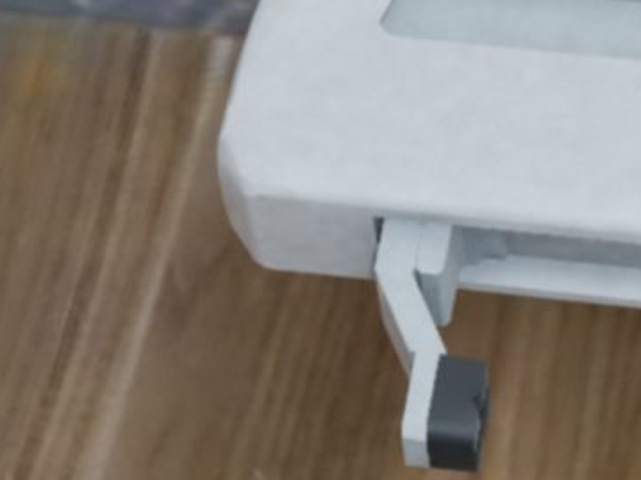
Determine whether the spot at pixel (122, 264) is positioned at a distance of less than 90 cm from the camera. no
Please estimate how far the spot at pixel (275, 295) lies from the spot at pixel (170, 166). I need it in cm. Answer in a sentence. The spot at pixel (275, 295) and the spot at pixel (170, 166) are 6 cm apart.
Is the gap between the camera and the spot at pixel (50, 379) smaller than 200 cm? yes
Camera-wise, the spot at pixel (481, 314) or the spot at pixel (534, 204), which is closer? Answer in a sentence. Depth-wise, of the spot at pixel (481, 314) and the spot at pixel (534, 204), the nearer is the spot at pixel (534, 204).
